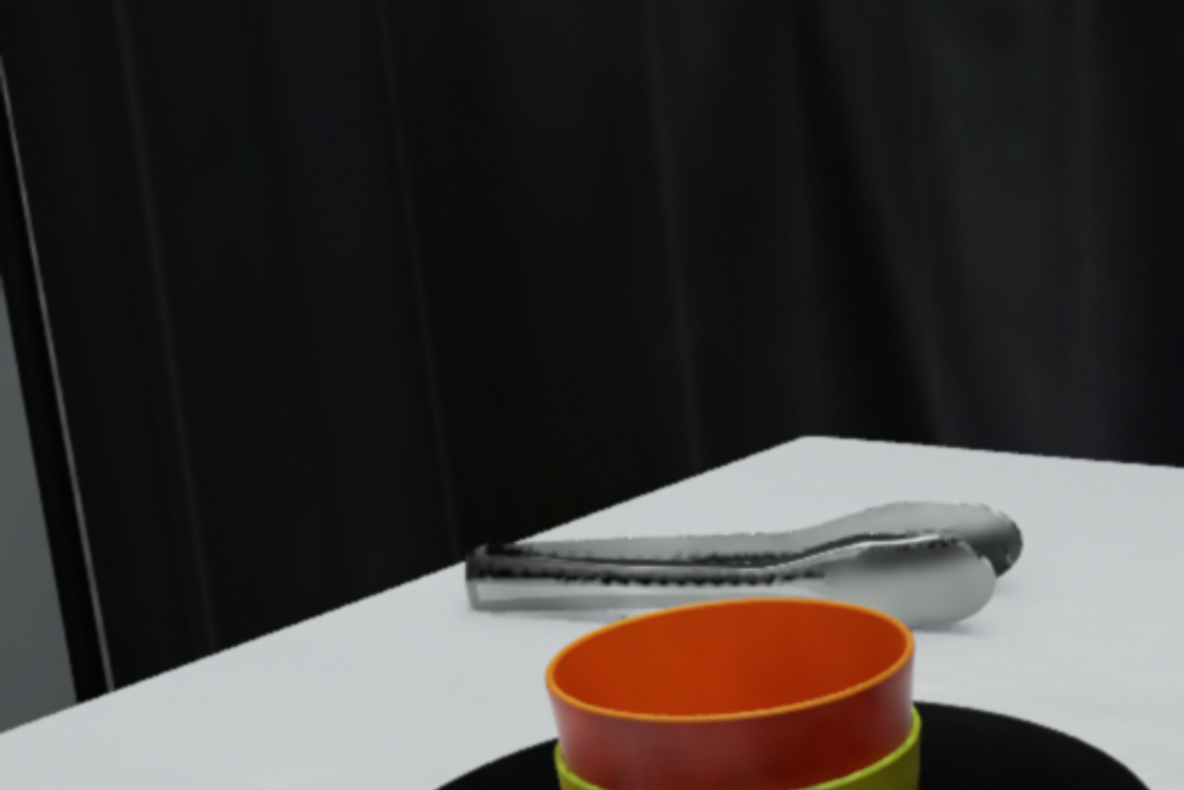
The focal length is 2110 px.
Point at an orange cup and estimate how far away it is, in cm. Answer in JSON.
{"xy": [840, 674], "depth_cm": 46.3}
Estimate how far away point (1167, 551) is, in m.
0.863
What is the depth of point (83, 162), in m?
1.938
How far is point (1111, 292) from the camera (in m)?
1.226
